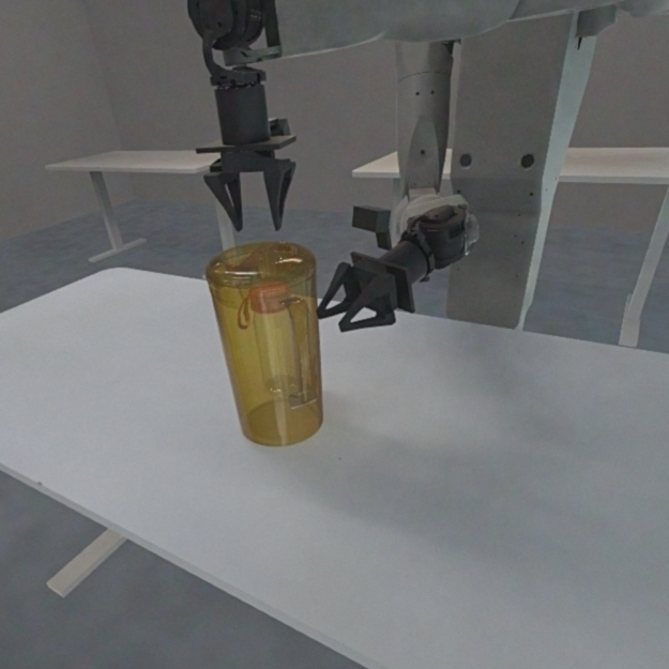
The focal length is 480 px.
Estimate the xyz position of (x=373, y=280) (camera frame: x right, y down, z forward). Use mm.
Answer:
(45, -61, 623)

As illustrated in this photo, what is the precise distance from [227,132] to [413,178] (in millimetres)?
655

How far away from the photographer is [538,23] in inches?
37.38

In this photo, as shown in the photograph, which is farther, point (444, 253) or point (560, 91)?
point (560, 91)

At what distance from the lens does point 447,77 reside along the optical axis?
1.13m

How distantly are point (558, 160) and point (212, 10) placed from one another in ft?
2.88

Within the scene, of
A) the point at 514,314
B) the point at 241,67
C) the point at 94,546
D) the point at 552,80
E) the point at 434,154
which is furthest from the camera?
the point at 94,546

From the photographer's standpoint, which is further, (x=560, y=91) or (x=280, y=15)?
(x=560, y=91)

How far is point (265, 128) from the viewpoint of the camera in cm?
59.0

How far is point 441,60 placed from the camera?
1.11 meters

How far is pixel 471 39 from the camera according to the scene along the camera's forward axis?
3.300 ft

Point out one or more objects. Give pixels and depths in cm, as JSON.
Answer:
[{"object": "yellow jug lid", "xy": [259, 269], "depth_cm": 61.1}, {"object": "yellow water jug", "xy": [271, 415], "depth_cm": 69.5}]

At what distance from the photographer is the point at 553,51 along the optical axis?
95.4 cm

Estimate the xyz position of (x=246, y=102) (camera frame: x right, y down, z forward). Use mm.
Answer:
(-98, -244, 565)

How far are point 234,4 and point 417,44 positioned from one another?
0.69m

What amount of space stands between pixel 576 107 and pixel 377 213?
2.804 feet

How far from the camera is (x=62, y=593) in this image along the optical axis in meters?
1.28

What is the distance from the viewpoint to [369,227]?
611mm
